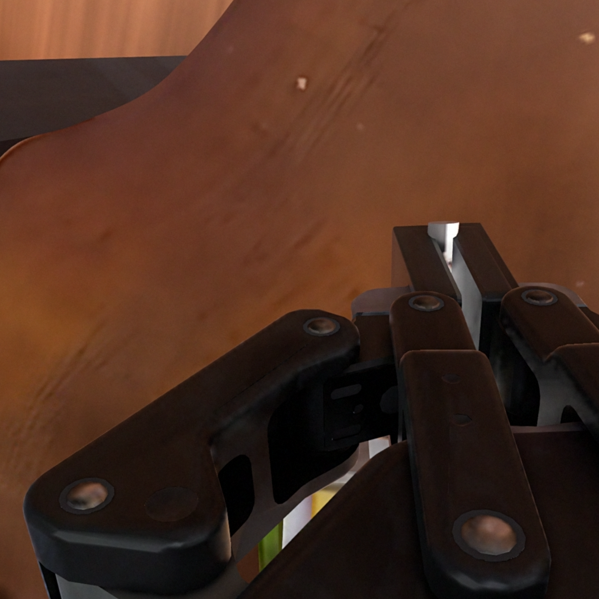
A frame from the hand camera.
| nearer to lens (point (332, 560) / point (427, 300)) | point (332, 560) |
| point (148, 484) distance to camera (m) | 0.09 |
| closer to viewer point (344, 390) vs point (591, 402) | point (591, 402) |
